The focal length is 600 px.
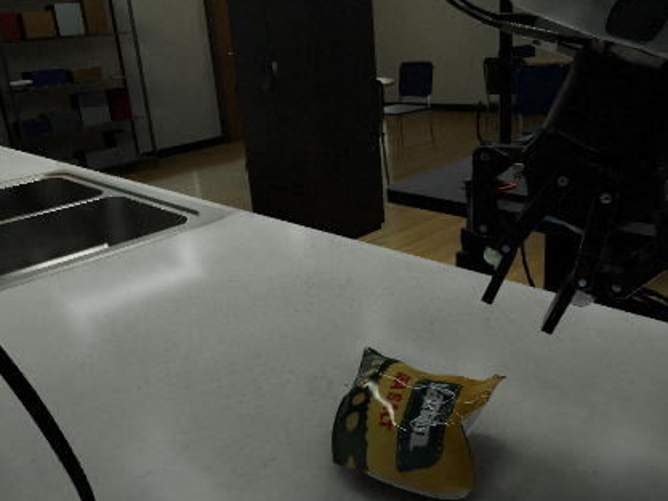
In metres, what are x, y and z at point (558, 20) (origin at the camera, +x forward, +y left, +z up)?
(0.287, -0.106, 0.110)

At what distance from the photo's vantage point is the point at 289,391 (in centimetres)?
54.7

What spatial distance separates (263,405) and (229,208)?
0.653m

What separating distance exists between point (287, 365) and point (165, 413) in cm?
12.3

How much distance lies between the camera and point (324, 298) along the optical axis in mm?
725

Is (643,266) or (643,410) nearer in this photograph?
(643,266)

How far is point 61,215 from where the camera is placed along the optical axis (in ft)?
4.130

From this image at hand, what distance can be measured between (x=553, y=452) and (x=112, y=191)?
117.0 cm

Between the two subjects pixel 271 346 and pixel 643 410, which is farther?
pixel 271 346

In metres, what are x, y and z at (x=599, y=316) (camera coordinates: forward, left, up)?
(0.636, -0.272, -0.067)

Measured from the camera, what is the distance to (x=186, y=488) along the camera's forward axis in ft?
1.441

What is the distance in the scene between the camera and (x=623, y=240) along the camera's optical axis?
78.6cm

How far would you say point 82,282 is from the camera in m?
0.834

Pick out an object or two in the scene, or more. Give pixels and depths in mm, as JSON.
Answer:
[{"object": "black power cord", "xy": [4, 359], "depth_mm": 287}]

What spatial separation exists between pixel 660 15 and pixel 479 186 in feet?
0.456

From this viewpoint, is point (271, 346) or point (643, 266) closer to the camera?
point (643, 266)

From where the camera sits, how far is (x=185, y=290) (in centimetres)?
77.9

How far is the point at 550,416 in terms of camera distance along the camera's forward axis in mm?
489
